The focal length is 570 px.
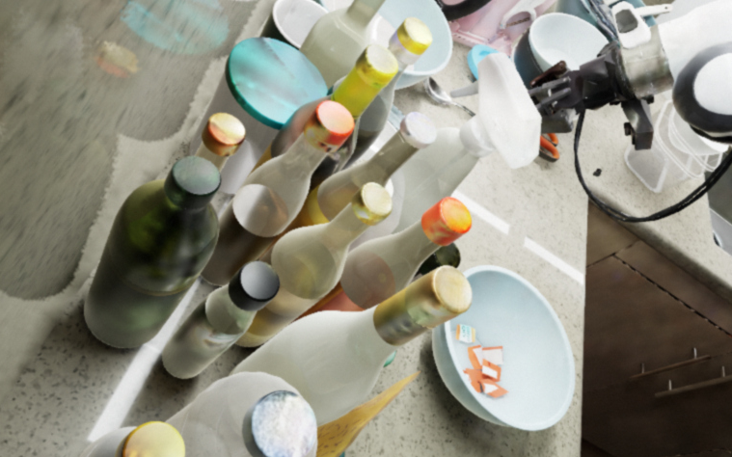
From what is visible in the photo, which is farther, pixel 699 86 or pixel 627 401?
pixel 627 401

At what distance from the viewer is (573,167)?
1.021 m

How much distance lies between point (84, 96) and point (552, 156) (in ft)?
2.891

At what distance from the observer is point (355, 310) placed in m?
0.484

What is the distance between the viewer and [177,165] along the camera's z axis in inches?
12.93

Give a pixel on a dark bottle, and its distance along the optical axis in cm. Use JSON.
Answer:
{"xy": [174, 214], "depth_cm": 34.3}

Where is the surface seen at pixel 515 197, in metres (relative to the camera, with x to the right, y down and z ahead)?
(0.229, -0.048, 0.891)

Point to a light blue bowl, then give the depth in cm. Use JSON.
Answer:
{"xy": [523, 342], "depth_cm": 70.1}

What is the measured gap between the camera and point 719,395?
4.736ft

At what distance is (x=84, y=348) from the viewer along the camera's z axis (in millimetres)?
466

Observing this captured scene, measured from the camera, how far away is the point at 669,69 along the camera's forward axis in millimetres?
757

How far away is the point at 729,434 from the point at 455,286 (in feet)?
5.363

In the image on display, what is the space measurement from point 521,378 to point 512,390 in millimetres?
20

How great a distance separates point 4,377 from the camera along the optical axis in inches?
14.13

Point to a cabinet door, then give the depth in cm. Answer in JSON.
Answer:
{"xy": [662, 328], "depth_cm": 130.2}

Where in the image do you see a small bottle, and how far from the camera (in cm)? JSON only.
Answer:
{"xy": [224, 307], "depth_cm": 38.1}

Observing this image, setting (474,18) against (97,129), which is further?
(474,18)

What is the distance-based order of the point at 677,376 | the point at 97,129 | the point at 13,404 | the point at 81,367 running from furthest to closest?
1. the point at 677,376
2. the point at 81,367
3. the point at 13,404
4. the point at 97,129

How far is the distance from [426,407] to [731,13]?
0.591 m

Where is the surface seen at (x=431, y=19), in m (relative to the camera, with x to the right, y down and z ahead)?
(0.094, -0.304, 0.842)

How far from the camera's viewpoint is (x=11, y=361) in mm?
348
